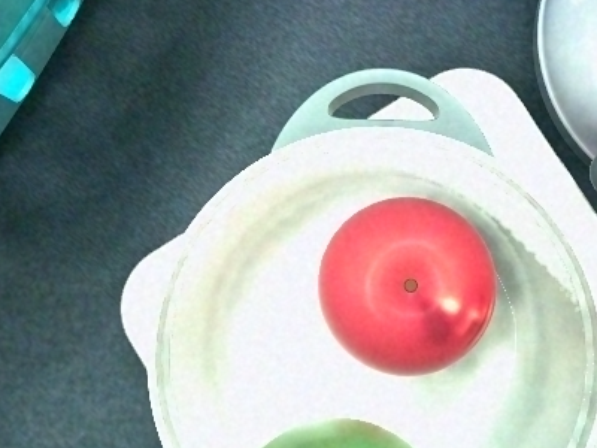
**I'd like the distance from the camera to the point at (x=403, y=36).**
29.8 cm

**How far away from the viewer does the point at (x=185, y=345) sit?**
22.6 cm

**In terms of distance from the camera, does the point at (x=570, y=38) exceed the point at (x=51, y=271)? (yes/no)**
no

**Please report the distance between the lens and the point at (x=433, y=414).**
25.0 cm

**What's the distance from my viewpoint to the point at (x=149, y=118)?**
30.4 cm

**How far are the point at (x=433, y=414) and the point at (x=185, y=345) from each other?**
8.2 cm

